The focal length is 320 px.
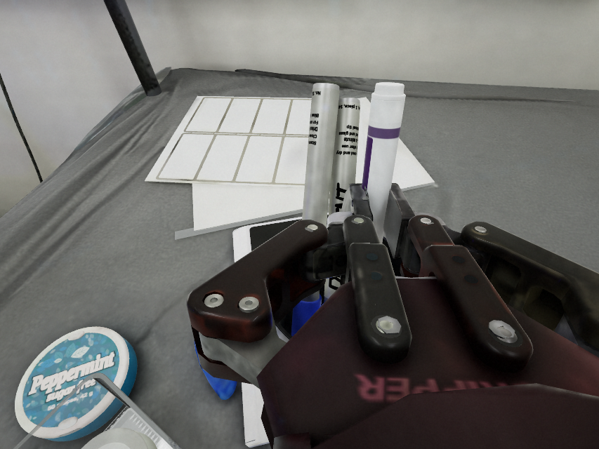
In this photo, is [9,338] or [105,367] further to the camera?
[9,338]

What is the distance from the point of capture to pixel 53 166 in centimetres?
92.9

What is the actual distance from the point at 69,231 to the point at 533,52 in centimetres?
70.6

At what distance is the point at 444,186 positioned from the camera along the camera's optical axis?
1.284ft

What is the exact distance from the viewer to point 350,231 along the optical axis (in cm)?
11.8

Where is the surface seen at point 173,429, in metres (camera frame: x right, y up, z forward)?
(-0.093, -0.150, 0.237)

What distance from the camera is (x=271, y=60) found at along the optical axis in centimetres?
59.0

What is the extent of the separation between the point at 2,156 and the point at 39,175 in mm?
398

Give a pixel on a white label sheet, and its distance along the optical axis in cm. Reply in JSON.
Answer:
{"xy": [270, 154], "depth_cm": 43.8}

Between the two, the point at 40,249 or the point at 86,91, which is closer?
the point at 40,249

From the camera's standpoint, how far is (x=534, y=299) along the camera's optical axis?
0.110 meters

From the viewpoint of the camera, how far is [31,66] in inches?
27.23

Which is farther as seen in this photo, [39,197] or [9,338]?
[39,197]

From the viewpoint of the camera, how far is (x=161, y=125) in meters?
0.502

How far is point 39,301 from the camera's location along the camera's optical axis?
0.310m

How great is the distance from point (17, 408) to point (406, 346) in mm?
294

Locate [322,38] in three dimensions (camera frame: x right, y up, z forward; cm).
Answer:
(4.0, 31.7, 54.6)

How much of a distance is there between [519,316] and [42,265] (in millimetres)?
413
